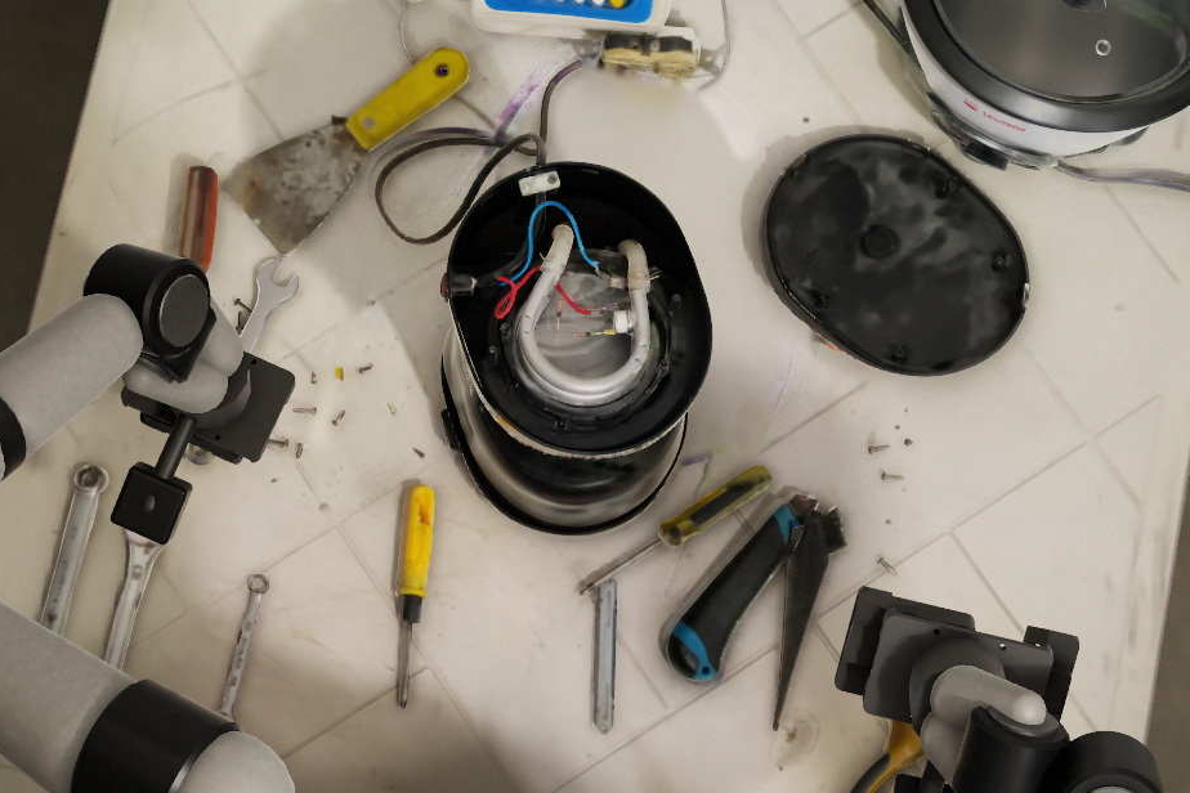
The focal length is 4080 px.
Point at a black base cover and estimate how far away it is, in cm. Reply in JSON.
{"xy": [863, 210], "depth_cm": 291.6}
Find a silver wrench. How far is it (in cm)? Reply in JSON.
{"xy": [264, 308], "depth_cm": 288.8}
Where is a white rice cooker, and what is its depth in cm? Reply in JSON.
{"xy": [1025, 120], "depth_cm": 275.8}
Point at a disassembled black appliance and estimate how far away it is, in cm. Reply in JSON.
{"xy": [537, 334], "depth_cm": 266.1}
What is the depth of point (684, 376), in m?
2.672
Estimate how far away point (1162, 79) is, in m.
2.755
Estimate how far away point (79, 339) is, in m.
2.497
